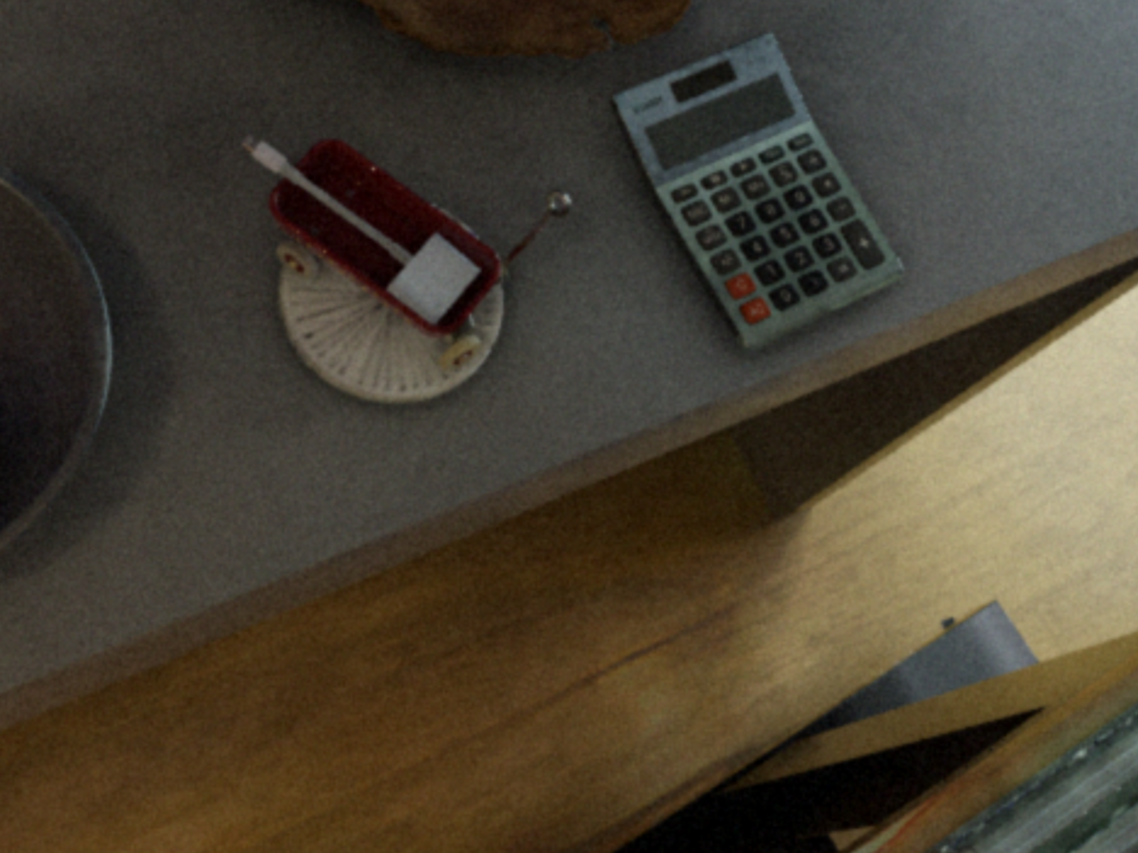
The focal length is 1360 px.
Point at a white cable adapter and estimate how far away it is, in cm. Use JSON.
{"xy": [426, 278], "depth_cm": 59.2}
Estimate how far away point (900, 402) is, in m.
1.178
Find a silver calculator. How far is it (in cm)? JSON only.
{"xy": [735, 176], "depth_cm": 67.2}
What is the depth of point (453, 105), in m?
0.677
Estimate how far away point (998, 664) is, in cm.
131.1
